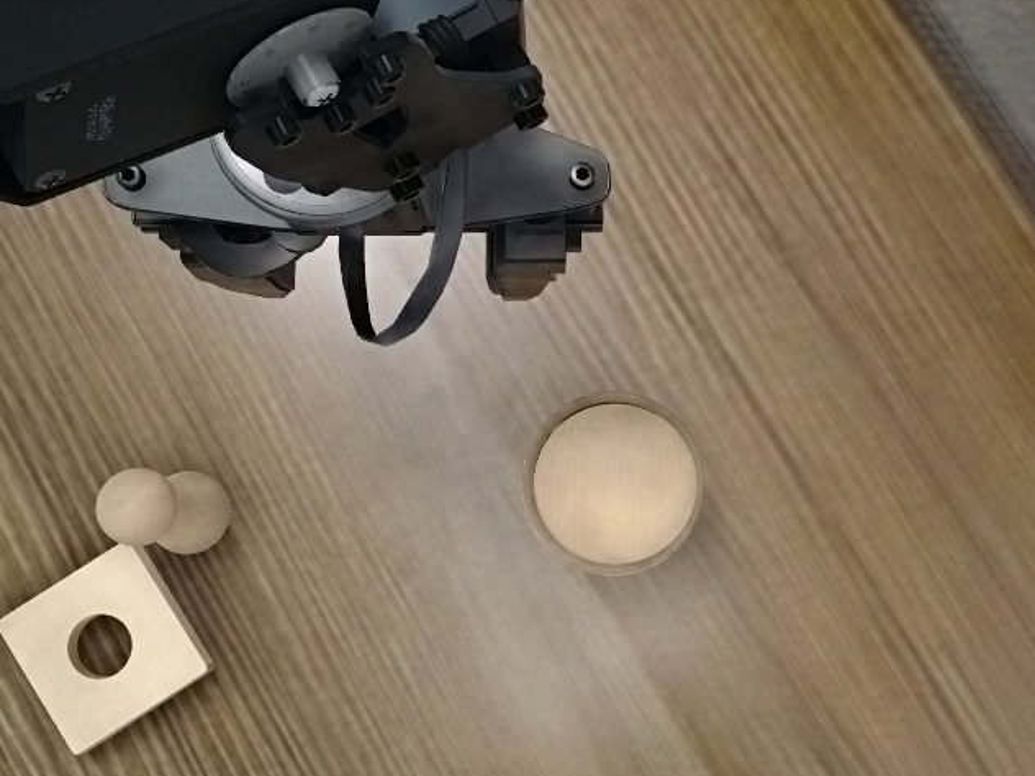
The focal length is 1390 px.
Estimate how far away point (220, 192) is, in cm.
28.2
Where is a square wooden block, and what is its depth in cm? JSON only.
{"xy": [67, 601], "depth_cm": 39.8}
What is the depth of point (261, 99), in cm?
18.0
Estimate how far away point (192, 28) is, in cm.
15.5
